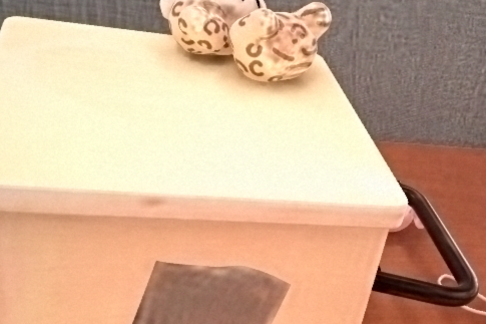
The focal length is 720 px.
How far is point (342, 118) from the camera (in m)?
0.301
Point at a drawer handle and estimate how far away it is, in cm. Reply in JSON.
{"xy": [397, 287], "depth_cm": 30.5}
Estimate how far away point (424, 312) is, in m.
0.373
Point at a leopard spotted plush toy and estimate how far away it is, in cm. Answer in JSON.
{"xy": [253, 49], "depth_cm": 30.1}
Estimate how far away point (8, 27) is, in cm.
30.8
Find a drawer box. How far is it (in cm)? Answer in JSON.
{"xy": [195, 207], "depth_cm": 23.0}
